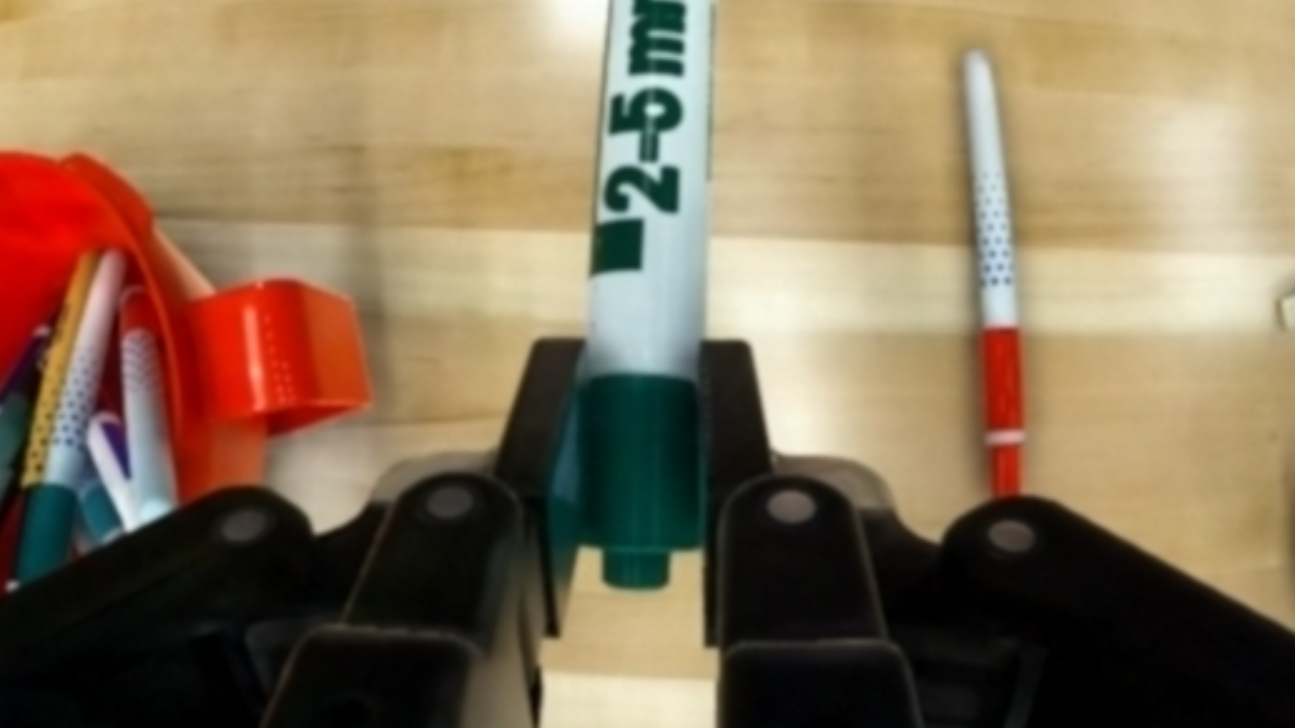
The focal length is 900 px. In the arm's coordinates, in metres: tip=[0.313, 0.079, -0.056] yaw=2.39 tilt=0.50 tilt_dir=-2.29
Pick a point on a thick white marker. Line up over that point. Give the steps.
Thick white marker: at (636, 192)
Spot straight below the gripper: (644, 399)
Gap right in the image ~ -0.001 m
Gap up in the image ~ 0.028 m
Image right, in the arm's axes = (cos(yaw), sin(yaw)) = (cos(2.39), sin(2.39)) = (-0.731, 0.683)
Image up, in the arm's axes = (-sin(yaw), cos(yaw)) = (-0.683, -0.731)
Move = gap right * image right + gap up * image up = -0.001 * (-0.731, 0.683) + 0.028 * (-0.683, -0.731) = (-0.018, -0.021) m
Goal = tip + move = (0.313, 0.079) + (-0.018, -0.021) = (0.295, 0.058) m
Distance to move = sqrt((-0.018)**2 + (-0.021)**2) = 0.028 m
Lined up to begin with (within 0.02 m)? 0.028 >= 0.02, so no
